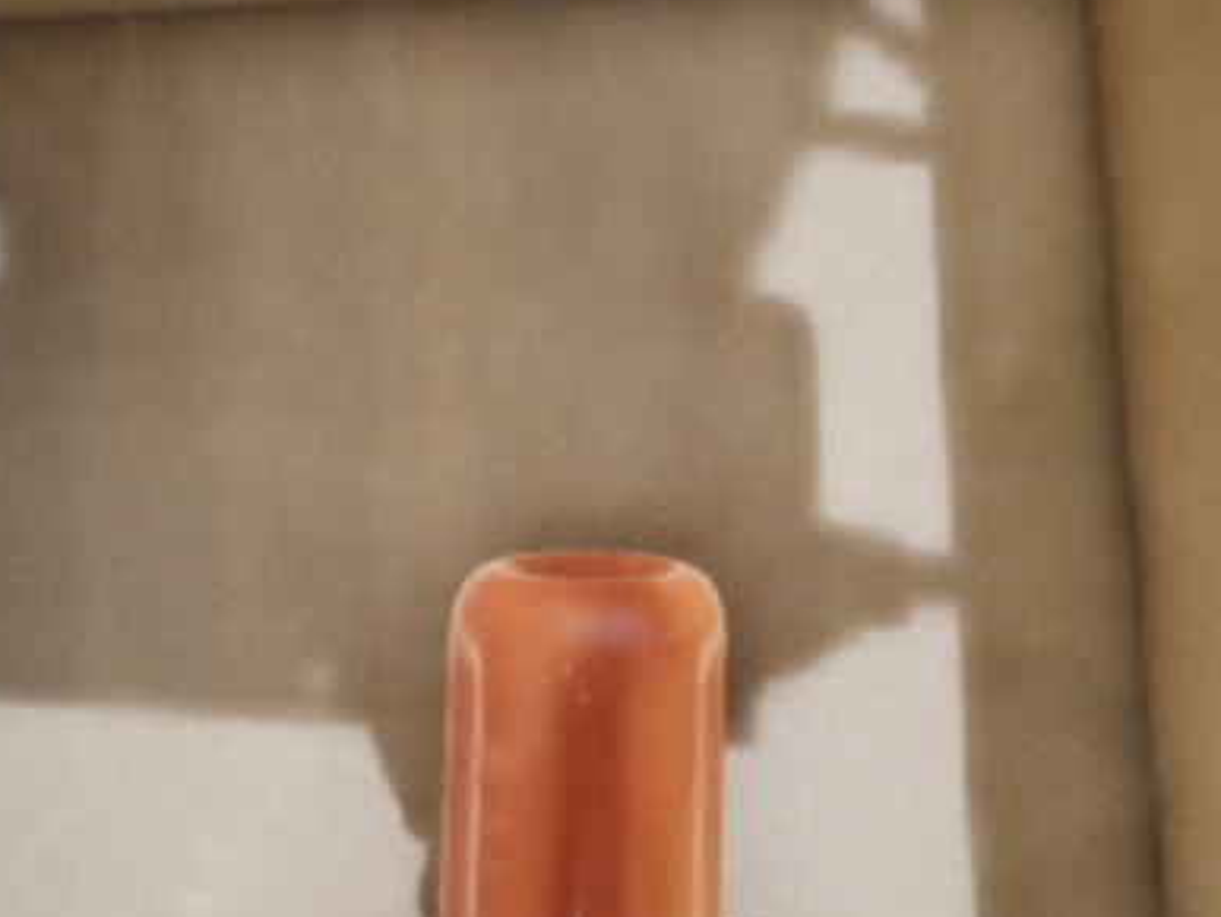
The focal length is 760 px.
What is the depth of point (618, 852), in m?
0.070
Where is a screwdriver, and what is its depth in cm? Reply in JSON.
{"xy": [596, 880], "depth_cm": 7.0}
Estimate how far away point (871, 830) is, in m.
0.116
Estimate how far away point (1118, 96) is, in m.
0.119
